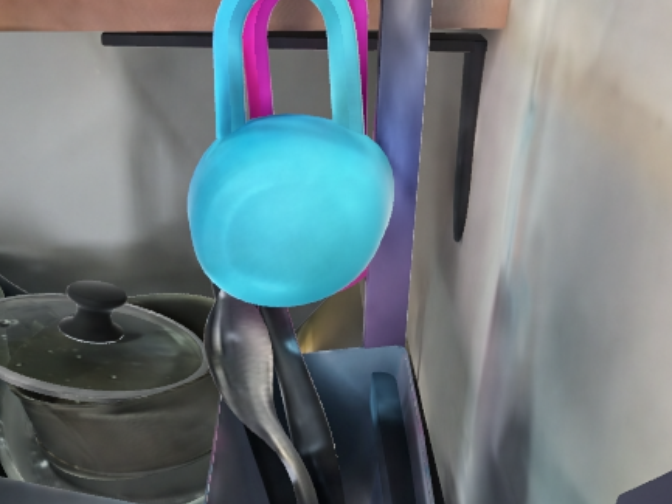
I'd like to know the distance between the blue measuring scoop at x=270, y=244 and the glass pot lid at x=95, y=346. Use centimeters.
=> A string stretched from the blue measuring scoop at x=270, y=244 to the glass pot lid at x=95, y=346 would measure 34.8 cm.
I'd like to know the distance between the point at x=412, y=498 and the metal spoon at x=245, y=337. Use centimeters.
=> A string stretched from the point at x=412, y=498 to the metal spoon at x=245, y=337 would measure 9.5 cm.
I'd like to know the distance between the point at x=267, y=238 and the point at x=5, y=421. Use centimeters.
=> A string stretched from the point at x=267, y=238 to the point at x=5, y=421 would measure 41.5 cm.
